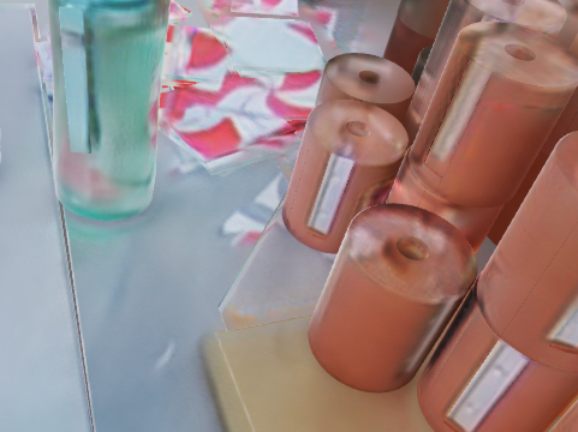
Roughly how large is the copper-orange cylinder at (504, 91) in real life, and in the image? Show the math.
Physical span ≈ 12.4 cm
Edge pixels: (458, 203), (531, 28)
Span in pixels = √((531 − 458)² + (203 − 28)²) = 190 px
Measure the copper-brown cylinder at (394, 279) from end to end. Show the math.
Physical span ≈ 12.5 cm
Edge pixels: (332, 377), (436, 214)
Span in pixels = √((436 − 332)² + (377 − 214)²) = 193 px
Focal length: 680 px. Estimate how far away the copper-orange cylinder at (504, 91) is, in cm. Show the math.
Distance = focal length × physical span ÷ span in pixels = 680 × 12.4 ÷ 190 = 44.4 cm
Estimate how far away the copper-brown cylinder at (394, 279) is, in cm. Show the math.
Distance = focal length × physical span ÷ span in pixels = 680 × 12.5 ÷ 193 = 44.0 cm
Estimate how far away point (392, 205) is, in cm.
43.4
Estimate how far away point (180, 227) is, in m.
0.54
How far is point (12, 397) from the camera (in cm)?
42.4
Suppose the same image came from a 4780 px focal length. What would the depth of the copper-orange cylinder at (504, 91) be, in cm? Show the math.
Distance = focal length × physical span ÷ span in pixels = 4780 × 12.4 ÷ 190 = 312.0 cm
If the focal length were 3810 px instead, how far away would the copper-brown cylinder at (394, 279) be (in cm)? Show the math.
Distance = focal length × physical span ÷ span in pixels = 3810 × 12.5 ÷ 193 = 246.8 cm
